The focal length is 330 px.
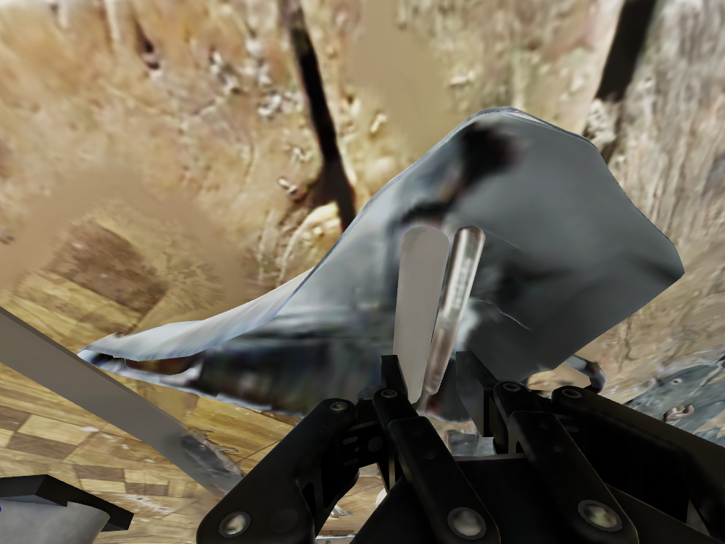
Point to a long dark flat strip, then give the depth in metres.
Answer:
(17, 334), 0.187 metres

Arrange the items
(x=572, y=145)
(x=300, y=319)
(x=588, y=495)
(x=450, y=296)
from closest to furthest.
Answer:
1. (x=588, y=495)
2. (x=572, y=145)
3. (x=450, y=296)
4. (x=300, y=319)

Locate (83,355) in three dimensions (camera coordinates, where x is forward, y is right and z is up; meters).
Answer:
(0.186, -0.157, -0.047)

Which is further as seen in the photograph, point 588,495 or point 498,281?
point 498,281

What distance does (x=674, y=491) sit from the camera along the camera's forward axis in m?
0.10

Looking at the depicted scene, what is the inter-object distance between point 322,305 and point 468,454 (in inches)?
10.92

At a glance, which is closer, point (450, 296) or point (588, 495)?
point (588, 495)

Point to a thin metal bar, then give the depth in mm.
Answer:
(454, 292), 148 mm

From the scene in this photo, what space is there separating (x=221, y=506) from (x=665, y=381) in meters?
0.34

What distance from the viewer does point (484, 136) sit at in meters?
0.10

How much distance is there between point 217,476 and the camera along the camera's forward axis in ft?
1.19

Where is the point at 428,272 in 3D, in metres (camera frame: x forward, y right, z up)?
(0.131, 0.027, 0.000)

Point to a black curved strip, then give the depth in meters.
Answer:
(597, 372), 0.239 meters

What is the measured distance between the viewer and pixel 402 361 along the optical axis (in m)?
0.18

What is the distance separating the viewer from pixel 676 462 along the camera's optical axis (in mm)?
85

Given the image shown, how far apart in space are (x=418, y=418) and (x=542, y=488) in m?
0.03

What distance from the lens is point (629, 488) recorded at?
9.6 centimetres

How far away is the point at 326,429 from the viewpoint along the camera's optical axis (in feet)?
0.34

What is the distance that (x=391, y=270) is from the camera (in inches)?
6.29

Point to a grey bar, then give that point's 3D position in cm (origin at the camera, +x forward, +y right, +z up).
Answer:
[414,311], at (14.8, 2.4, -1.8)

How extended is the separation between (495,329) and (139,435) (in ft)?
0.99
